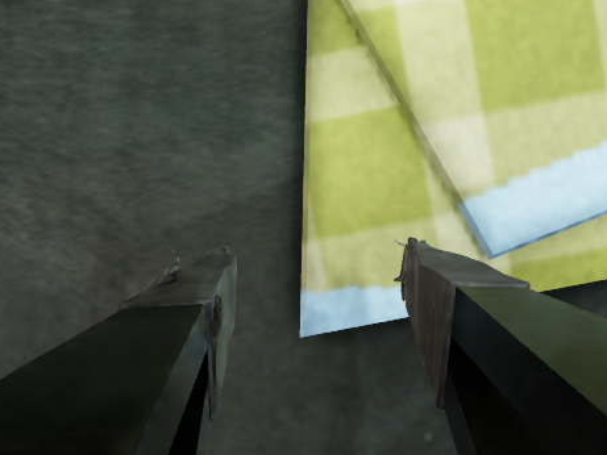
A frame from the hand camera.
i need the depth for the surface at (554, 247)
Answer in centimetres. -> about 17.3 centimetres
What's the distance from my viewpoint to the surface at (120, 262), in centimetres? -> about 18.5 centimetres
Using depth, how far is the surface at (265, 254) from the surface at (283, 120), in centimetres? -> about 3.2 centimetres
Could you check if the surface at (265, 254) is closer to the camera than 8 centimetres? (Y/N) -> N
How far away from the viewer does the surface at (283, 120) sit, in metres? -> about 0.180 metres
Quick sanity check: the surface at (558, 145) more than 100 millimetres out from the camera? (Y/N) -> Y
